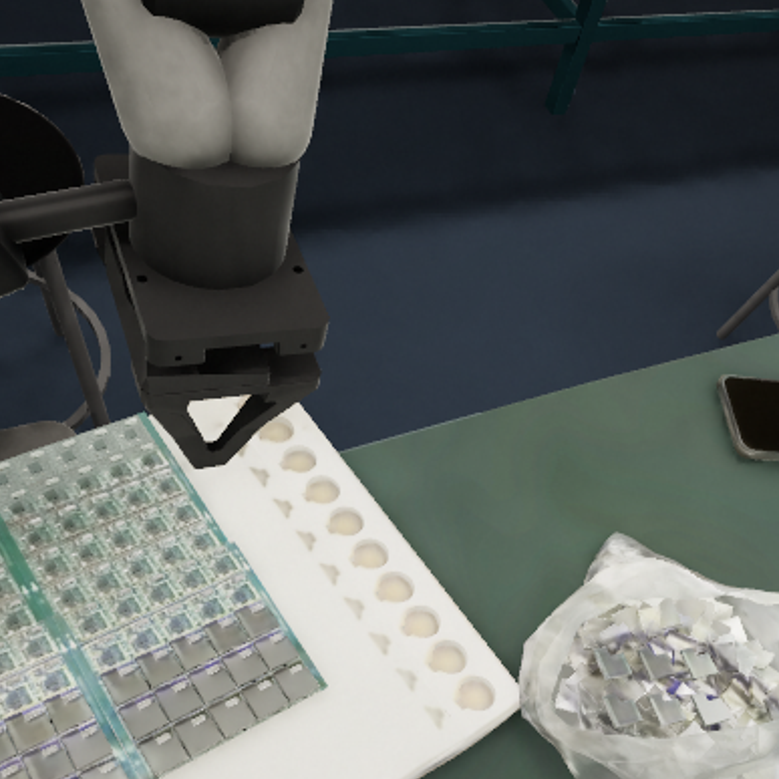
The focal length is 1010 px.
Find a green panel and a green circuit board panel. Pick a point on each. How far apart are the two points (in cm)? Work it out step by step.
Green panel: pixel (141, 643), depth ≈ 55.2 cm
Green circuit board panel: pixel (21, 719), depth ≈ 51.0 cm
Gap across the image ≈ 5.6 cm
Depth gap = 55.2 - 51.0 = 4.2 cm
Distance = sqrt(gap across the image^2 + depth gap^2) = sqrt(5.6^2 + 4.2^2) = 7.0 cm
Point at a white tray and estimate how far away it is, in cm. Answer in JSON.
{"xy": [411, 600], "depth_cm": 61.9}
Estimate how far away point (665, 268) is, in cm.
210.5
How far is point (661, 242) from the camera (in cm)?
215.4
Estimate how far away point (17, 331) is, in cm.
158.0
